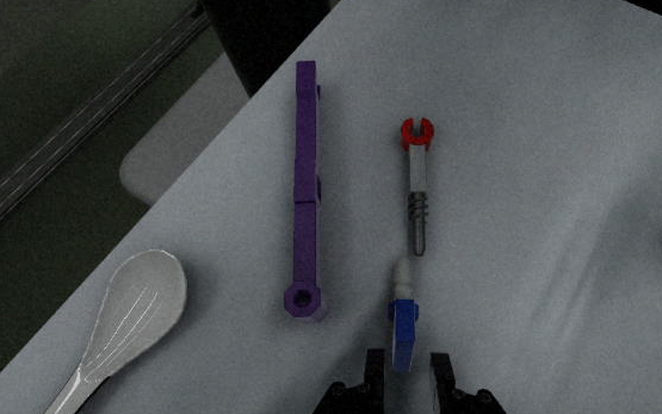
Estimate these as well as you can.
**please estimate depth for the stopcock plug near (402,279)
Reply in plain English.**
The stopcock plug near (402,279) is at a depth of 0.194 m.

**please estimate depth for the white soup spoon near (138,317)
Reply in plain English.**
The white soup spoon near (138,317) is at a depth of 0.218 m.

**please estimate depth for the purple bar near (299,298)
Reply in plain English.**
The purple bar near (299,298) is at a depth of 0.191 m.

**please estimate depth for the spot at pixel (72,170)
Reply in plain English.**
The spot at pixel (72,170) is at a depth of 1.017 m.

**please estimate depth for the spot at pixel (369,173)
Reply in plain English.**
The spot at pixel (369,173) is at a depth of 0.238 m.

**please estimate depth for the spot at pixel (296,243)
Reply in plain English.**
The spot at pixel (296,243) is at a depth of 0.199 m.

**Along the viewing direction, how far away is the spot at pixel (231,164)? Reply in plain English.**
Relative to the camera, the spot at pixel (231,164) sits at a depth of 0.253 m.

